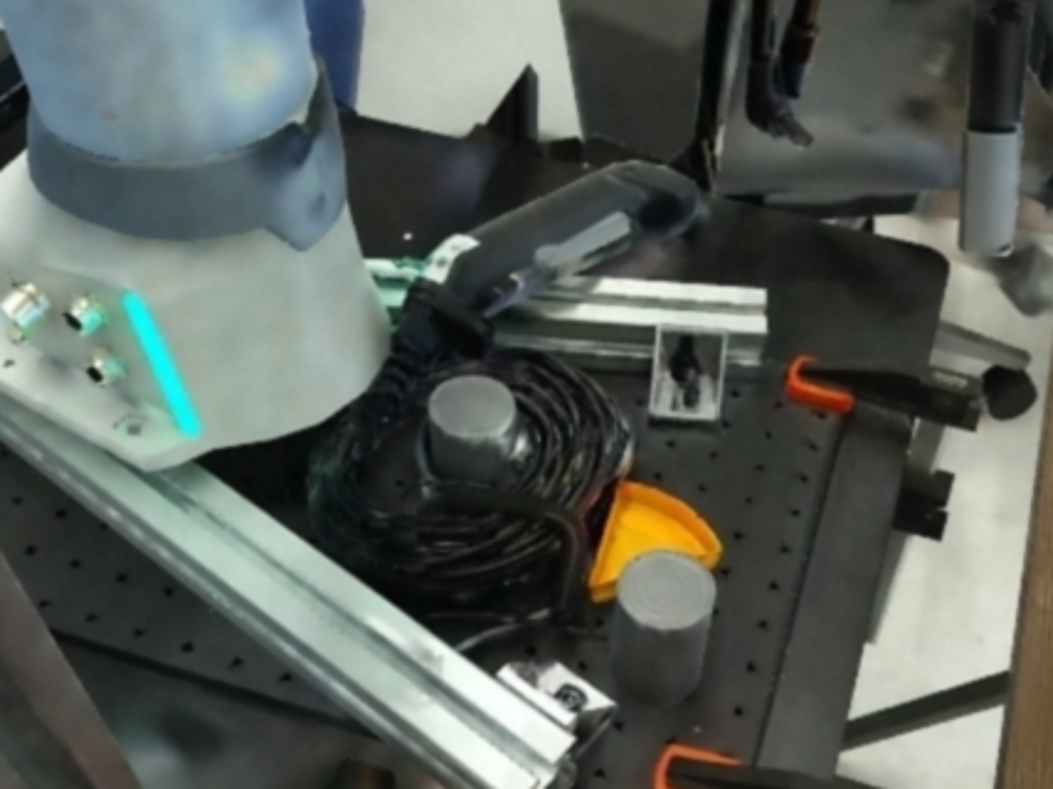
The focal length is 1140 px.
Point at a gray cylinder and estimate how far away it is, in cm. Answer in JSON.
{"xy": [671, 583], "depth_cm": 49.3}
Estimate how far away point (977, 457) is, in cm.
163.3
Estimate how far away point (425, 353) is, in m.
0.56
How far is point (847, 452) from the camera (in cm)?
64.7
